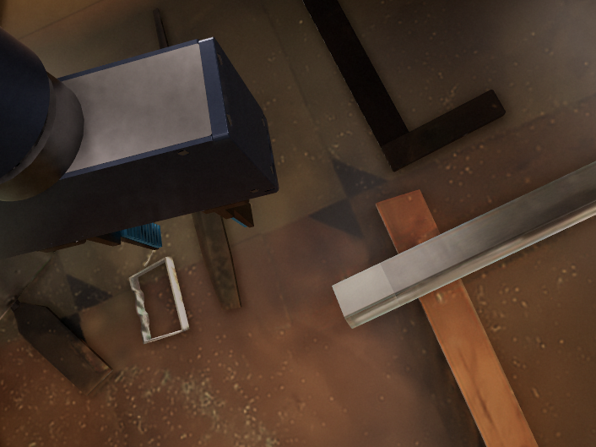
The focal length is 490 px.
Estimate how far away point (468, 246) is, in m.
0.428
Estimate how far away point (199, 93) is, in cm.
17.9
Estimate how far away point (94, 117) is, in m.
0.184
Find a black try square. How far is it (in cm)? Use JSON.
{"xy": [363, 92], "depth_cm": 49.3}
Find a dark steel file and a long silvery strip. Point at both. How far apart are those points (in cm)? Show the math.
Dark steel file: pixel (203, 225), depth ~ 49.9 cm
Long silvery strip: pixel (397, 274), depth ~ 43.4 cm
Gap across the image ~ 19.3 cm
Depth gap = 49.9 - 43.4 = 6.5 cm
Straight-line distance = sqrt(gap across the image**2 + depth gap**2) = sqrt(19.3**2 + 6.5**2) = 20.4 cm
